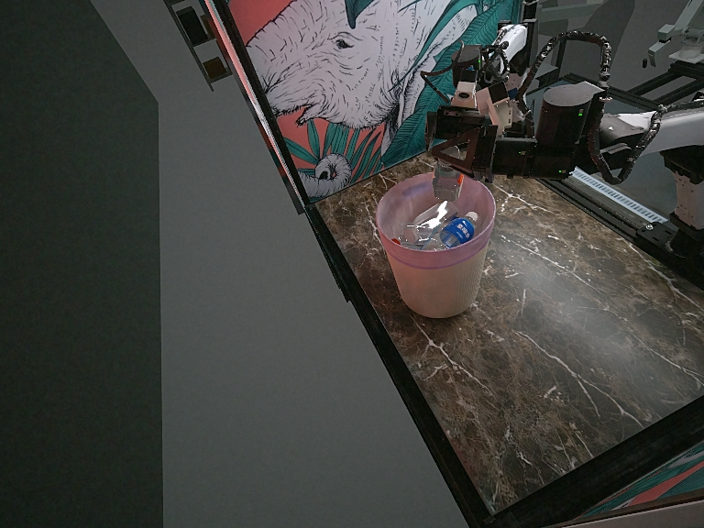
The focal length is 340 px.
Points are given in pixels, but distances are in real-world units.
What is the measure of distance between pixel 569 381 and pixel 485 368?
6.80 inches

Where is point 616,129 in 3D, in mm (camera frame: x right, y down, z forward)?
(379, -193, 489)

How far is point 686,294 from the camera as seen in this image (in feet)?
2.643

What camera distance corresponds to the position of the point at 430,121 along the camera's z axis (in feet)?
2.333

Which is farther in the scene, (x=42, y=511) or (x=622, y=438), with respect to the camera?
(x=42, y=511)

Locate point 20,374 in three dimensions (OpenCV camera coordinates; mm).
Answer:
(-1123, 374, 1155)

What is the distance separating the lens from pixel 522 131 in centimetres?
115.0

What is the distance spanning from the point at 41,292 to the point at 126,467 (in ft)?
2.602

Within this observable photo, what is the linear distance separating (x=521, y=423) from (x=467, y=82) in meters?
0.697

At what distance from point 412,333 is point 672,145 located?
2.053 feet

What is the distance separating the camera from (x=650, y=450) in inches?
26.80

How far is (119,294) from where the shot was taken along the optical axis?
1.901m

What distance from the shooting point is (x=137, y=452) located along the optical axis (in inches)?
58.85

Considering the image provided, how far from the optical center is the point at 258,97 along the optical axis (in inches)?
42.14

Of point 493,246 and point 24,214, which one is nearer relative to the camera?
point 493,246

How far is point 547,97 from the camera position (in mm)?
450

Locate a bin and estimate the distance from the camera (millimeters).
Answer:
[419,285], 800 millimeters

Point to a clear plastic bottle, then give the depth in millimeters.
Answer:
[450,181], 655 millimeters

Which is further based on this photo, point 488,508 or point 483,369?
point 483,369
